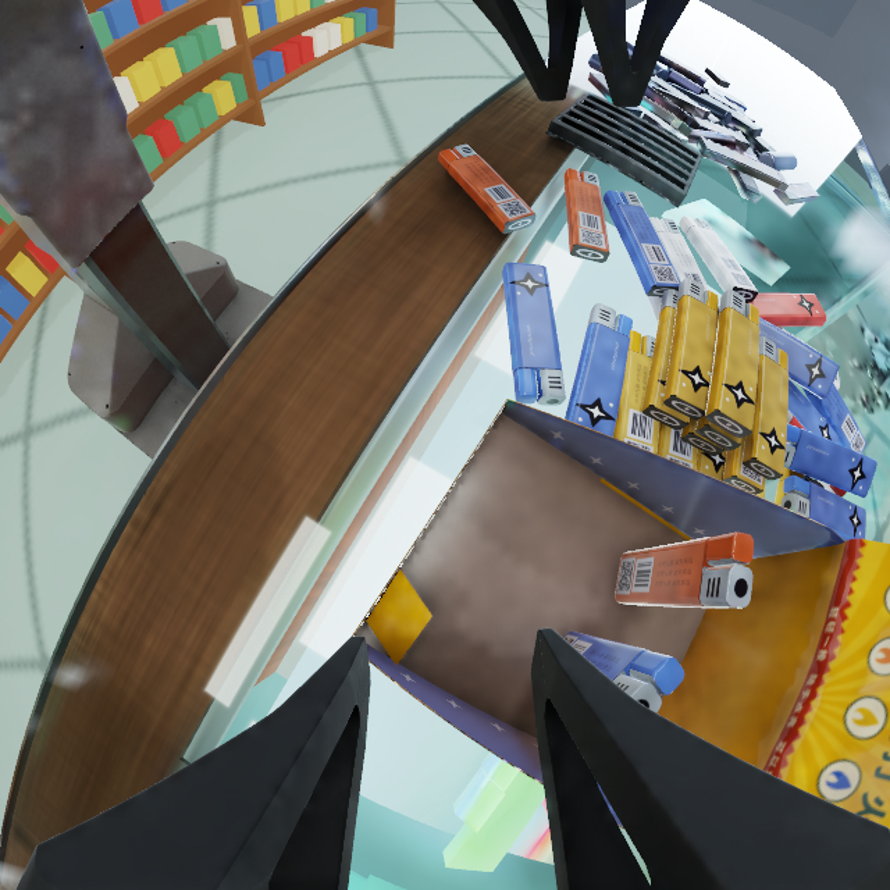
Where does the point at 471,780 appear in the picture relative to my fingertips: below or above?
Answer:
Below
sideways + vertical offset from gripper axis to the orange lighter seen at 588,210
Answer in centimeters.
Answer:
9.2 centimeters right, then 13.2 centimeters up
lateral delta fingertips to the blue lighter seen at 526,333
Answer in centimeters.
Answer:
4.0 centimeters right
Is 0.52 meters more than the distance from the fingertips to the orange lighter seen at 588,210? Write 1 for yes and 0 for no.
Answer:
1
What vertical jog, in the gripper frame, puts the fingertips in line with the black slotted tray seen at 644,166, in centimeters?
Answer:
18.6 centimeters up
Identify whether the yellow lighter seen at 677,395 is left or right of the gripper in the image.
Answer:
Right
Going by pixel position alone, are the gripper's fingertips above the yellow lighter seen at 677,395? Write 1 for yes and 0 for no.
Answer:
0
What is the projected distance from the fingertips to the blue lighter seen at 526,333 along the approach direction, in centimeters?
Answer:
15.5 centimeters
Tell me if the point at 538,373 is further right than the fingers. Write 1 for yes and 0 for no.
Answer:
1
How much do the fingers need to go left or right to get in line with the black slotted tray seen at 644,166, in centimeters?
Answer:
15.5 centimeters right
